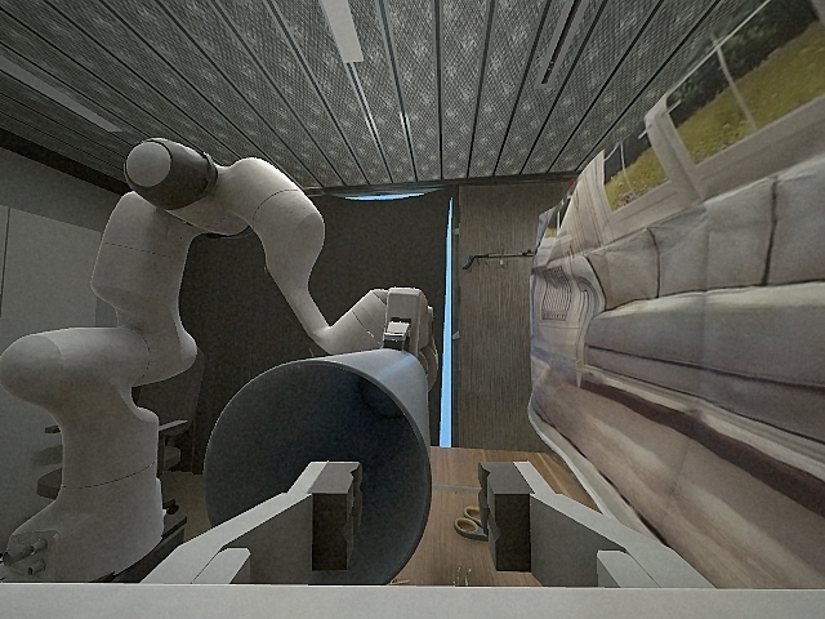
lateral offset of the surface at (267, 495) from the gripper fingers? Left 7.1 centimeters.
What's the vertical misalignment between the gripper heading and the surface at (267, 495), seen in the wrist cam? Down 3.3 centimeters.
how far is the hand from the surface at (815, 450) at the finger tips About 43.6 centimeters.
how far till the fingertips are even with the surface at (267, 495) About 4.4 centimeters.
